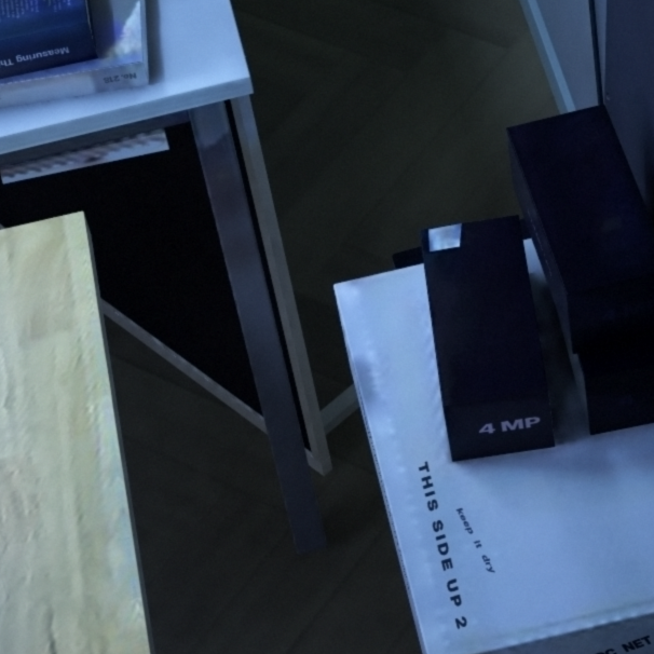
Question: Which is nearer in depth, pixel 157,490 or the black box at pixel 505,387? Answer in a sentence.
Answer: Of the two, pixel 157,490 and the black box at pixel 505,387, the one nearest the camera is the black box at pixel 505,387.

Question: Tell which is farther away: pixel 504,334 or pixel 126,276. Answer in a sentence.
Answer: Of the two, pixel 504,334 and pixel 126,276, the farther is pixel 126,276.

Question: What's the range from the camera to pixel 257,287? (Unit: centimeters) No need to be exact. Answer in a sentence.
Answer: Seen from the camera, pixel 257,287 lies at a depth of 262 centimeters.

Question: what depth is pixel 12,630 at
(Unit: centimeters) No need to be exact. Answer in a sentence.
Answer: Seen from the camera, pixel 12,630 lies at a depth of 207 centimeters.

Question: Compute the depth of pixel 457,228 in camera coordinates. (Unit: centimeters) No need to be exact. Answer in a sentence.
Answer: Seen from the camera, pixel 457,228 lies at a depth of 236 centimeters.

